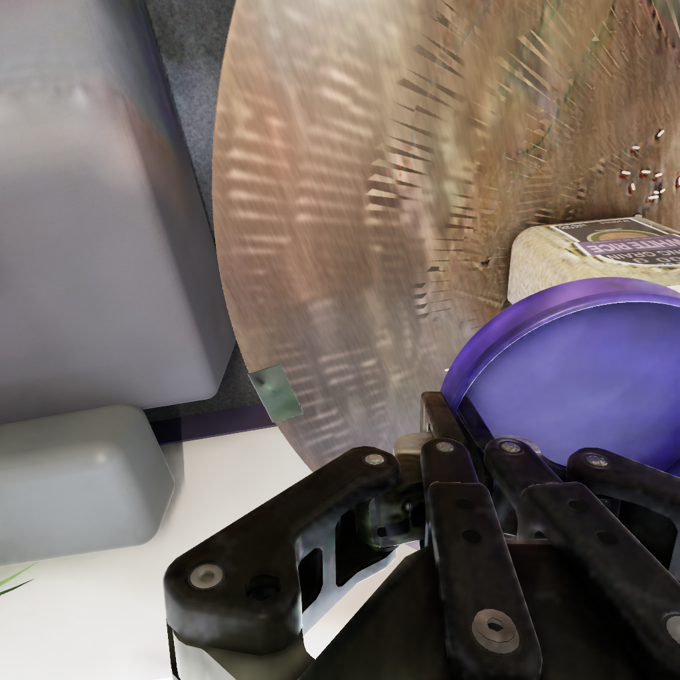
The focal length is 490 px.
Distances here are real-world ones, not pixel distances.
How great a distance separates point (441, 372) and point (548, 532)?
30.9cm

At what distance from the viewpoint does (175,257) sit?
41.11 inches

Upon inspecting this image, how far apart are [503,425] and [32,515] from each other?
1192 millimetres

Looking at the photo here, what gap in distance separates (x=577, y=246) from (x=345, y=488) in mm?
244

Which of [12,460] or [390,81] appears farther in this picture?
[12,460]

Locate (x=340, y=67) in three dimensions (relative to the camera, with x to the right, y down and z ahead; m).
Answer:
(0.001, -0.166, 0.295)

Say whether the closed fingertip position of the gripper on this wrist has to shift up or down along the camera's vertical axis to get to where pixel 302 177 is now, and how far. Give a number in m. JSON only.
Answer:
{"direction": "up", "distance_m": 0.135}

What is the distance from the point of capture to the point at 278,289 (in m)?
0.359

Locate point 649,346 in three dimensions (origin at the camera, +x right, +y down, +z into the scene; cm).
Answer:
(9.9, 0.2, 15.5)

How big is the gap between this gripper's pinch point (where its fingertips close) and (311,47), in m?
0.242

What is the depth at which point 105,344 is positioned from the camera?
3.607ft

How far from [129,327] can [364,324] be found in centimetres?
86.0

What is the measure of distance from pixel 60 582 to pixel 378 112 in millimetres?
1306

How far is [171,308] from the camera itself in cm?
106.4

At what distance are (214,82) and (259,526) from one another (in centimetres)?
137.9

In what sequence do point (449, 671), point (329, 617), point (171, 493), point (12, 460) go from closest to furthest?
1. point (449, 671)
2. point (329, 617)
3. point (12, 460)
4. point (171, 493)

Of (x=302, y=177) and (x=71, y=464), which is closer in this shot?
(x=302, y=177)

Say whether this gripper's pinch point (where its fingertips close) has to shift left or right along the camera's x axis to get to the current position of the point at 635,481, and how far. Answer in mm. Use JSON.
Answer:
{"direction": "right", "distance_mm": 29}

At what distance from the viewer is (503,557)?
0.077 m

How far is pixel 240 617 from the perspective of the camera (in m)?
0.073

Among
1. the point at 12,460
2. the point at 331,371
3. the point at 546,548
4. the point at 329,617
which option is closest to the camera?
the point at 546,548

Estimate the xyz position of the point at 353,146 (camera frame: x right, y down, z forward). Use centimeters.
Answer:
(0.9, -12.6, 31.6)

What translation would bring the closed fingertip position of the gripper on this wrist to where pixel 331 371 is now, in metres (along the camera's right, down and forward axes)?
(-0.042, -0.002, 0.225)

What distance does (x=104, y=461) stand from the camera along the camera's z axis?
1004 millimetres

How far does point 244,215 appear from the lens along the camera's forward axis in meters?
0.334

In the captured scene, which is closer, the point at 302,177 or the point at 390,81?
the point at 390,81

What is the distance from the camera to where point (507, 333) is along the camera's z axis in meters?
0.140
